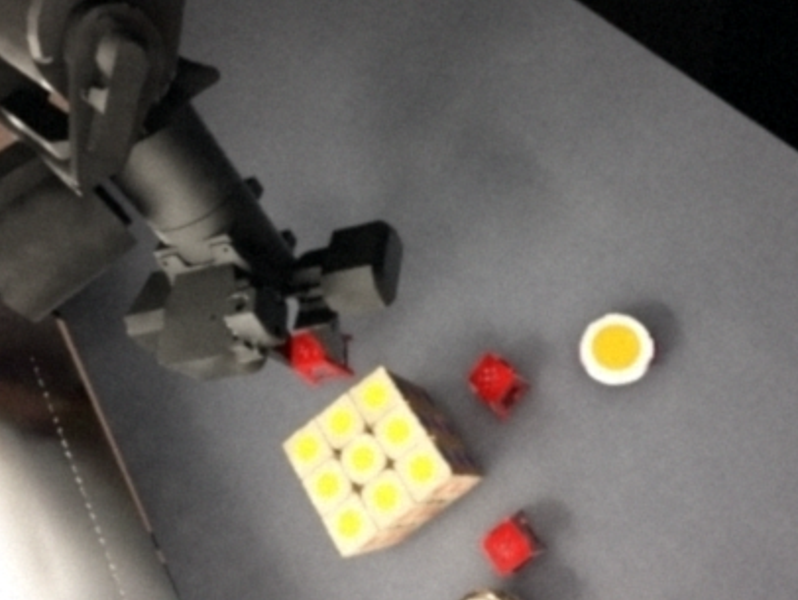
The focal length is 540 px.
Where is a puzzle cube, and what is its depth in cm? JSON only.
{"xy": [370, 467], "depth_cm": 34.5}
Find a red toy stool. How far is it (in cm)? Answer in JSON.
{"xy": [315, 359], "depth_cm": 40.5}
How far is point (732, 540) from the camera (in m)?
0.359
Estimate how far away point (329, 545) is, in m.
0.431
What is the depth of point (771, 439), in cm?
36.7
